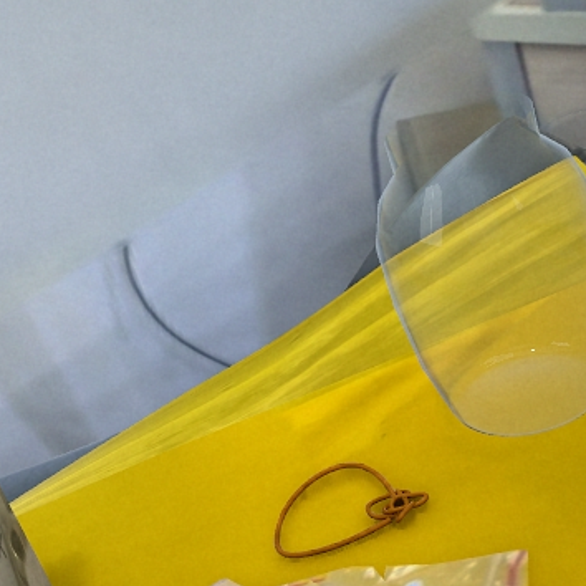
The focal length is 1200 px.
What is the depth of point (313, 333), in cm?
97.0
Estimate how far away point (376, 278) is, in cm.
100.6
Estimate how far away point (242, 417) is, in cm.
86.3
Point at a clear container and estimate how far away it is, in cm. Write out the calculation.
Location: (535, 298)
Edges: (455, 97), (538, 433)
Size in pixels = √((538 − 455)² + (433 − 97)²) = 346 px
True size ≈ 18.9 cm
Distance from the camera = focal length × true size ÷ size in pixels = 1200 × 18.9 ÷ 346 = 65.5 cm
